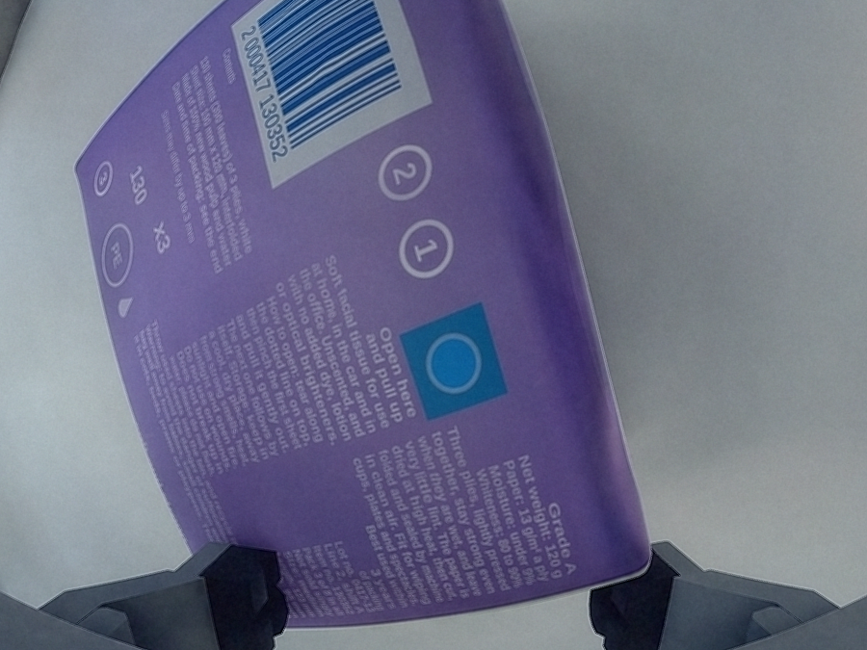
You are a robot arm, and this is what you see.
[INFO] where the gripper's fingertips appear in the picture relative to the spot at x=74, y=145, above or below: below
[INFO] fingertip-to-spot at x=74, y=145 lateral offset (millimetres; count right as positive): -176
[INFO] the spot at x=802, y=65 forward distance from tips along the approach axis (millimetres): 10
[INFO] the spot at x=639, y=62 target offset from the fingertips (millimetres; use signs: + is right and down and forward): +57, -127, +24
